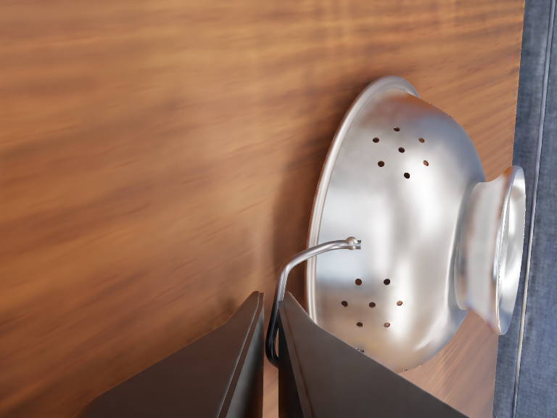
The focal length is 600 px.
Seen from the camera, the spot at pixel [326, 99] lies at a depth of 16.6 cm.
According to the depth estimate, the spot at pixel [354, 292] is 15.2 cm from the camera.
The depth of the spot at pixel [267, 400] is 17.1 cm.
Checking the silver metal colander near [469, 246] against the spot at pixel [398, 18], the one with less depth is the silver metal colander near [469, 246].
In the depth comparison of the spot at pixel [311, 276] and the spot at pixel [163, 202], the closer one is the spot at pixel [163, 202].
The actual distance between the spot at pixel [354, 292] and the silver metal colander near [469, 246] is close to 3.4 cm.
